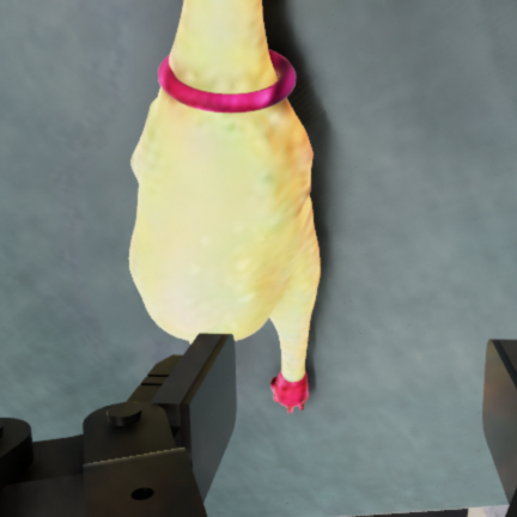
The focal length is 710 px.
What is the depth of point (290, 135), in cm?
25.2
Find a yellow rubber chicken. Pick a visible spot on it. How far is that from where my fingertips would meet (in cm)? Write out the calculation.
Where the fingertips would meet: pixel (359, 384), depth ≈ 15.0 cm
Yellow rubber chicken: pixel (233, 274), depth ≈ 25.9 cm
Ahead = object depth − fingertip depth = 25.9 − 15.0 = 10.9 cm
Right of the fingertips ≈ -4.5 cm
Down from the fingertips ≈ -2.1 cm
Distance = √(ahead² + right² + down²) = √(10.9² + (-4.5)² + (-2.1)²) = 12.0 cm
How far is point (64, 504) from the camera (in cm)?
10.1
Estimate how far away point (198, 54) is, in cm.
23.3
